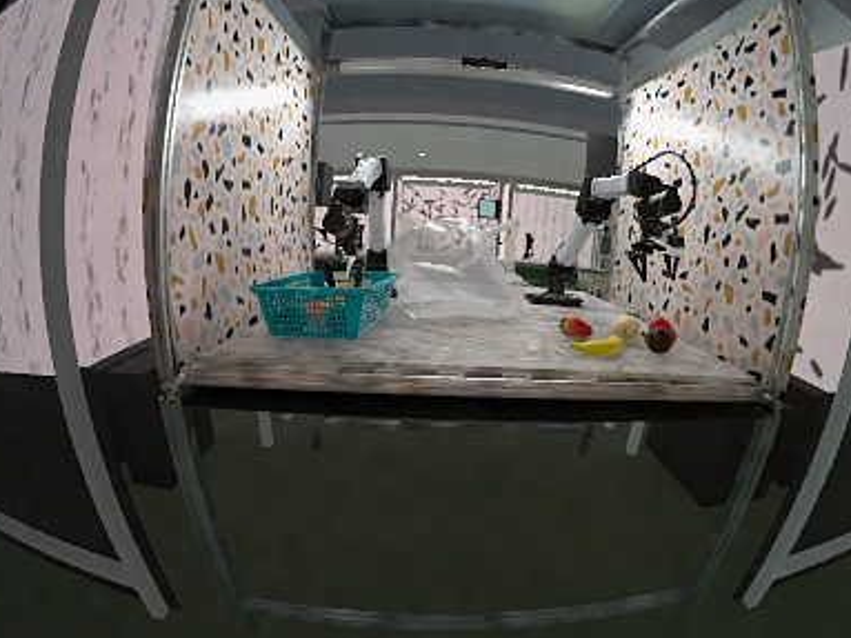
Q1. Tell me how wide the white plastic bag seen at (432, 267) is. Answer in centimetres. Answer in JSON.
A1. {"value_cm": 31}

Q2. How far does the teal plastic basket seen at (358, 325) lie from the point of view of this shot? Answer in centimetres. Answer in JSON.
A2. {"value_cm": 76}

